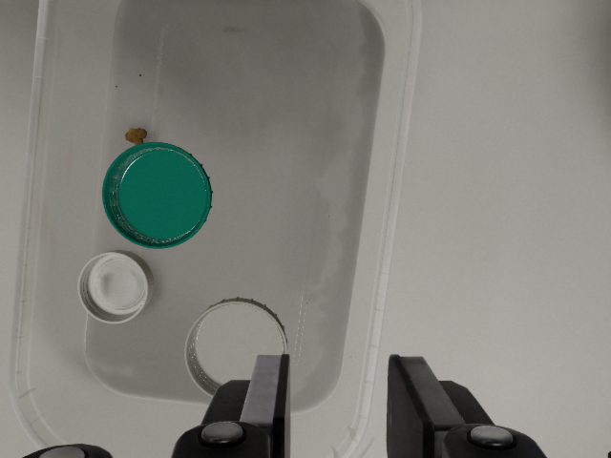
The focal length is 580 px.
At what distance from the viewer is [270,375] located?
104 millimetres

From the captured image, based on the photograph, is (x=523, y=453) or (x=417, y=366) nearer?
(x=523, y=453)

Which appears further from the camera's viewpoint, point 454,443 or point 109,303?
point 109,303

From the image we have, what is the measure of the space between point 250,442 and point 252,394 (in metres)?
0.022

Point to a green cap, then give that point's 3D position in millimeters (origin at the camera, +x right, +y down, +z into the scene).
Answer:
(152,179), at (-60, -19, 230)

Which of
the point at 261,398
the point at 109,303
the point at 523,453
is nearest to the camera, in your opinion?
the point at 523,453

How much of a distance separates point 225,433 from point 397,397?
1.68 inches

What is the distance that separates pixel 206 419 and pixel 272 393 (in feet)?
0.037

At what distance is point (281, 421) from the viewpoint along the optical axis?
83 mm

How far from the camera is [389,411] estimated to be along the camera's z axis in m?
0.116

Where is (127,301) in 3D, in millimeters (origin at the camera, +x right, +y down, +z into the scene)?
(-71, 29, 235)

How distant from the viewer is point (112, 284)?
0.234 metres

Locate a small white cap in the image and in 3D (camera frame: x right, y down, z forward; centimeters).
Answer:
(129, 284), at (-7.0, 2.2, 23.4)

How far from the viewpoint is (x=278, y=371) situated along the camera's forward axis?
0.347 feet

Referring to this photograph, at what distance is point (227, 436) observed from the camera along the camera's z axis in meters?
0.072

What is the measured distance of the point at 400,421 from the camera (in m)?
0.102

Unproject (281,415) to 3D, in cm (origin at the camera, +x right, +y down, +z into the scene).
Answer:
(-0.3, 2.7, 8.4)

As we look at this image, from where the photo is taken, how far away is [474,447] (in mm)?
72
